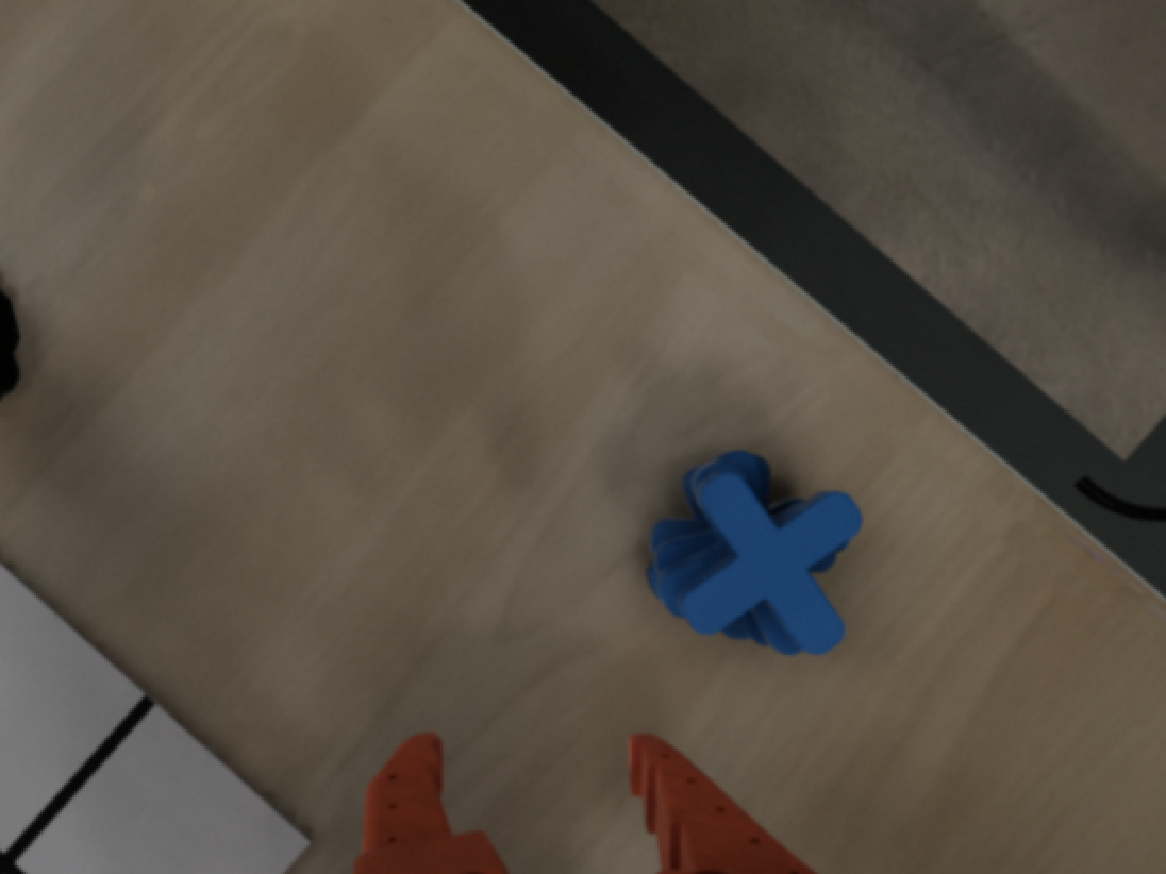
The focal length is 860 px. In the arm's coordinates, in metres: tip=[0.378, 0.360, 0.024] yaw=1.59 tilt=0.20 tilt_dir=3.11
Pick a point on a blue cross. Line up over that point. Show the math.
Blue cross: pixel (792, 592)
Spot straight below the gripper: (550, 668)
Gap right in the picture ≈ 0.056 m
Gap up in the picture ≈ 0.029 m
Picture right, in the arm's axes = (cos(yaw), sin(yaw)) = (cos(1.59), sin(1.59)) = (-0.019, 1.000)
Picture up, in the arm's axes = (-sin(yaw), cos(yaw)) = (-1.000, -0.019)
Move = gap right × picture right + gap up × picture up = 0.056 × (-0.019, 1.000) + 0.029 × (-1.000, -0.019) = (-0.030, 0.055) m
Goal = tip + move = (0.378, 0.360) + (-0.030, 0.055) = (0.348, 0.415) m
Length of the move = √((-0.030)² + 0.055²) = 0.063 m
Already lined up (within 0.02 m)? 0.063 ≥ 0.02, so no
